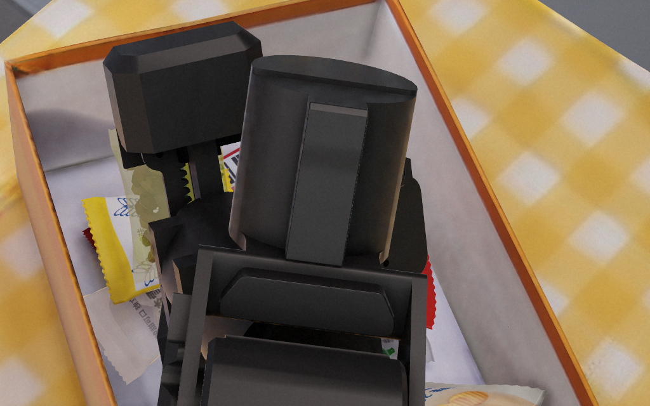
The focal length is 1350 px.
* **lens-to-spot at [310, 89] distance:** 44 cm
* **distance from camera to the spot at [310, 324]:** 44 cm
* **the spot at [69, 245] z-depth:** 73 cm
* **the spot at [413, 374] depth:** 42 cm
* **lens-to-spot at [137, 405] distance:** 69 cm
